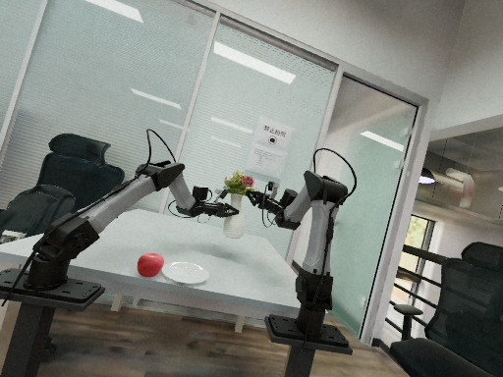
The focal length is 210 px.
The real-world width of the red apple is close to 0.070 metres.
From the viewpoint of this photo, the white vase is 0.928 metres away.
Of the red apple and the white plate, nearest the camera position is the red apple.
